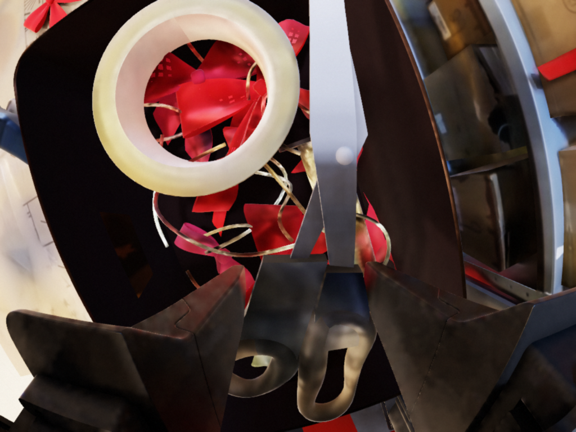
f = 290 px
1. Quick one: depth of the clear tape roll seen at (x=182, y=23)?
1: 0.067 m
2: 0.224 m
3: 0.123 m
4: 0.410 m
3
2. So how far away from us is the scissors seen at (x=286, y=316) in this picture?
1: 0.179 m
2: 0.102 m
2
3. Say the depth of the point at (x=143, y=181).
1: 0.131 m
2: 0.280 m
1
4. Can you estimate how far the clear tape roll seen at (x=182, y=23) is from the scissors seen at (x=286, y=316)?
1: 0.094 m
2: 0.148 m
2
5. Is the point at (x=4, y=317) more in the foreground than the point at (x=226, y=76)?
1: Yes
2: No
2
